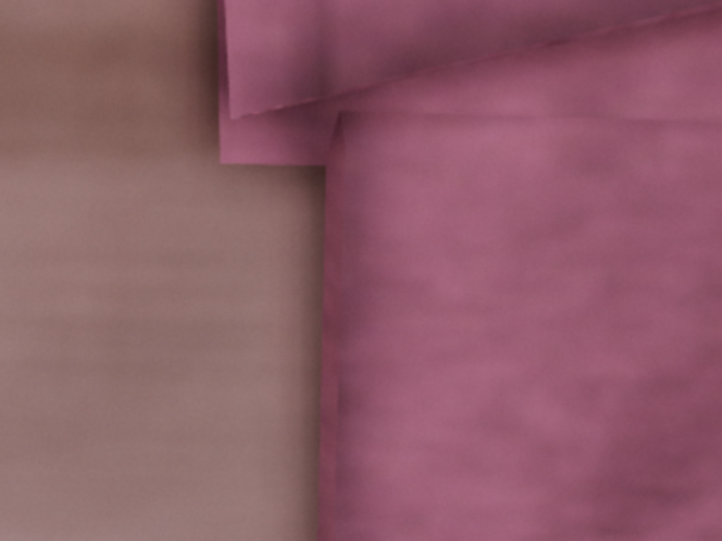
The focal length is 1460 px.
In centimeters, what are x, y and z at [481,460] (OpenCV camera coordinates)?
(0.9, 1.4, 10.8)

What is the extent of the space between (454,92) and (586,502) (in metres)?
0.04

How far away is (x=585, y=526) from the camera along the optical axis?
111mm

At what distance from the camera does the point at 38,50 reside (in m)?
0.10

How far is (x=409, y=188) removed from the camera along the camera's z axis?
0.10 metres

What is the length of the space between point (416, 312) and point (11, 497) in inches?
1.50

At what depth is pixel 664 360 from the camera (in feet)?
0.34

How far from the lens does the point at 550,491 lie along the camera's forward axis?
11.0 cm

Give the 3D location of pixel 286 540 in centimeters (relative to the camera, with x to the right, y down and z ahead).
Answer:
(-0.6, 2.2, 11.8)

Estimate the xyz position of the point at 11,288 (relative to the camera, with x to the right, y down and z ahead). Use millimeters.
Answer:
(-26, 1, 105)

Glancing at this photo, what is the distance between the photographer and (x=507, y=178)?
0.315 ft

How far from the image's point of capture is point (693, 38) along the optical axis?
3.61 inches

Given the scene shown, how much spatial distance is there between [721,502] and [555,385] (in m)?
0.02

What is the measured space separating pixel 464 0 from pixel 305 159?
1.7 centimetres

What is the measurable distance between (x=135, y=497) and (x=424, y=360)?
28 millimetres

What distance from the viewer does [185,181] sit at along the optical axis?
0.10 meters

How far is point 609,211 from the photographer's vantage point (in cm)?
9.7
